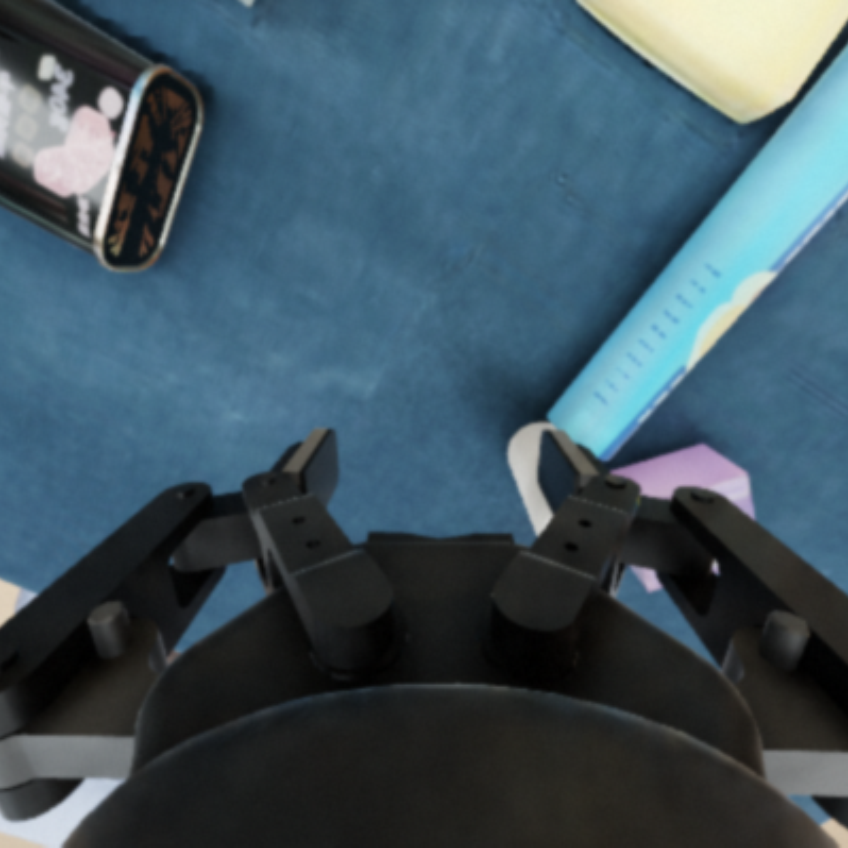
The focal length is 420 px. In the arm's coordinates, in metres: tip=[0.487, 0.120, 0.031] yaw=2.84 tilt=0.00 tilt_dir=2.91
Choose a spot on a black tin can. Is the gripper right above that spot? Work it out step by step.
Black tin can: at (26, 94)
Going straight down, the gripper lands at: (435, 372)
Gap right in the image ~ -0.177 m
Gap up in the image ~ 0.134 m
Image right, in the arm's axes = (cos(yaw), sin(yaw)) = (cos(2.84), sin(2.84)) = (-0.955, 0.297)
Image up, in the arm's axes = (-sin(yaw), cos(yaw)) = (-0.297, -0.955)
Move = gap right * image right + gap up * image up = -0.177 * (-0.955, 0.297) + 0.134 * (-0.297, -0.955) = (0.129, -0.181) m
Target = tip + move = (0.487, 0.120) + (0.129, -0.181) = (0.616, -0.061) m
Length of the move = sqrt(0.129**2 + (-0.181)**2) = 0.222 m
Lined up (within 0.02 m)? 0.222 >= 0.02, so no
